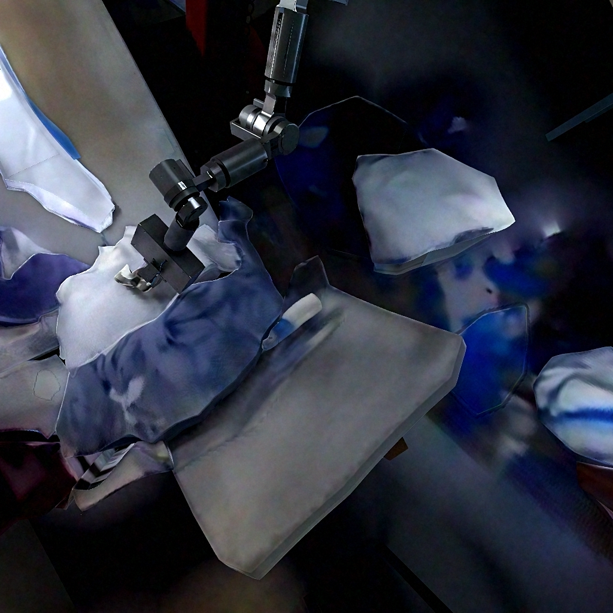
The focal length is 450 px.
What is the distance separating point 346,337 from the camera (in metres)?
1.123

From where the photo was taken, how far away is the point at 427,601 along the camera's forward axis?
4.944 ft

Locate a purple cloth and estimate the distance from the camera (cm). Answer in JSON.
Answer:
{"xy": [23, 292], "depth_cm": 100.5}

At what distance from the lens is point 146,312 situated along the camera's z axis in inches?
40.90

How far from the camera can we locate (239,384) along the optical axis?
1.146m

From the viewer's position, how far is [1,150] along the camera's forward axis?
1039mm

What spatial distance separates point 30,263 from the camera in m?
1.023

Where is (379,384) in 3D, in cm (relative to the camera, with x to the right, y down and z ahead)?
(15.4, 16.4, 94.4)

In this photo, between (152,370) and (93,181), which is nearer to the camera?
(152,370)

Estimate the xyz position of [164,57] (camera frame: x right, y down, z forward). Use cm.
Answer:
(-51.4, -90.2, 161.5)

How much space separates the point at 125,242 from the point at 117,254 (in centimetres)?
3.5

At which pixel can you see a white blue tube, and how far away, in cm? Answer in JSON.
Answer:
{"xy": [295, 314], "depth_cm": 111.9}

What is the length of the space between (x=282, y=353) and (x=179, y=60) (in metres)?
1.176

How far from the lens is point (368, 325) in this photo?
1114 millimetres

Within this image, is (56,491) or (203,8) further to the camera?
(203,8)

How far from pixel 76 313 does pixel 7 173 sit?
1.188ft

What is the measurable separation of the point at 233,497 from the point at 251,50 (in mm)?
1577

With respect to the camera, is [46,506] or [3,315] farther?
[46,506]

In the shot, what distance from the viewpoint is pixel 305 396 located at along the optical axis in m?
1.032
